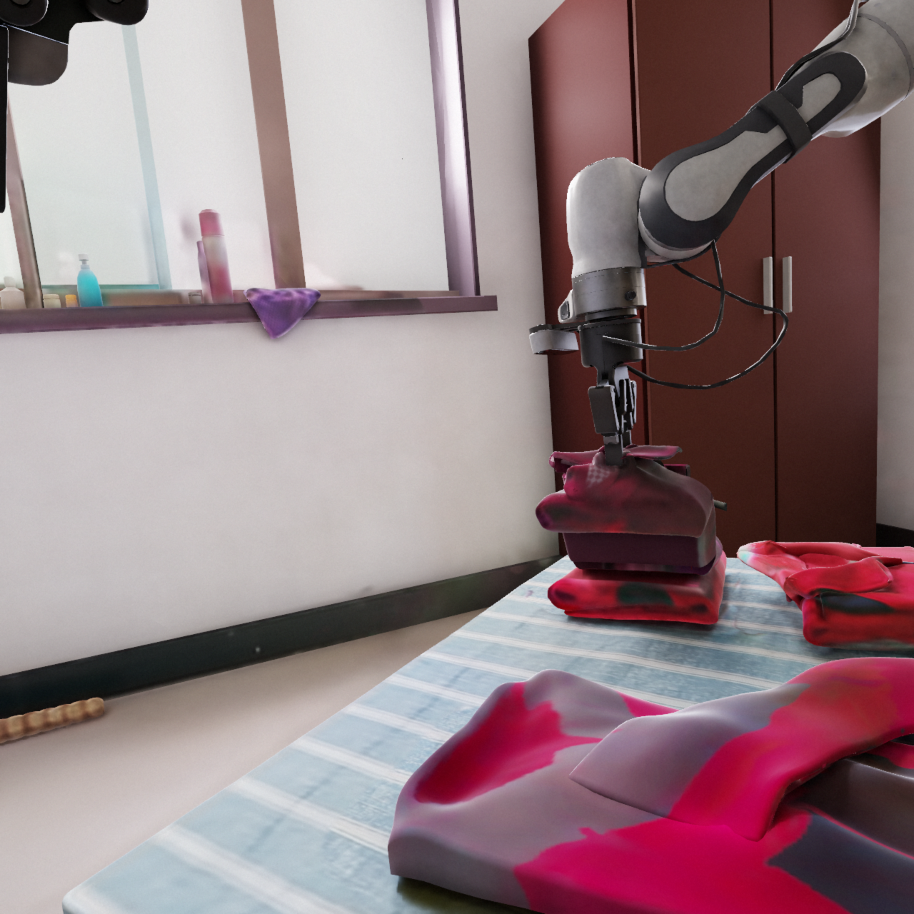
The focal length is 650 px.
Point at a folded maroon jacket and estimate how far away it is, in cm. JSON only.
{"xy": [595, 515], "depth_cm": 81.8}
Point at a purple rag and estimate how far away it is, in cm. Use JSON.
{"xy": [289, 310], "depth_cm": 186.1}
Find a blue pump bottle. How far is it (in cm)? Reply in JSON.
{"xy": [84, 292], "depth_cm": 172.8}
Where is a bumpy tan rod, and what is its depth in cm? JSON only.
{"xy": [18, 725], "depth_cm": 161.1}
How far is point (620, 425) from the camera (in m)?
0.79
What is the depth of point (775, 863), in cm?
39.4
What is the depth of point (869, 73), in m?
0.67
